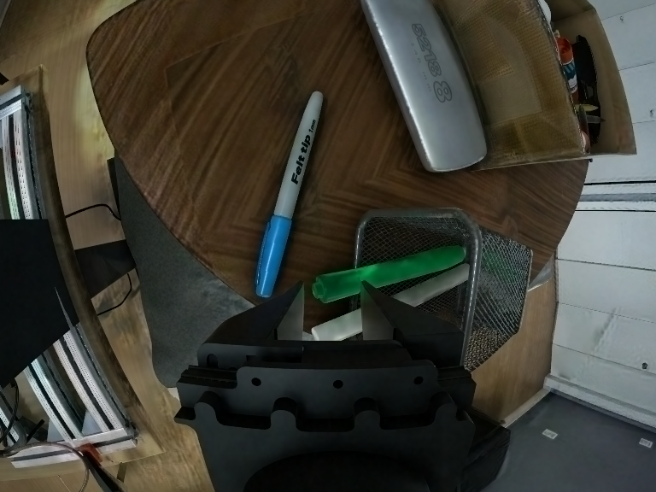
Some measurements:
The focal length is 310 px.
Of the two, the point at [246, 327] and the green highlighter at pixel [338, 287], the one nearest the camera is the point at [246, 327].
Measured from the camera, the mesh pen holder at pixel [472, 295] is 13 cm away.
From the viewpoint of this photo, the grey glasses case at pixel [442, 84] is 19 cm away.
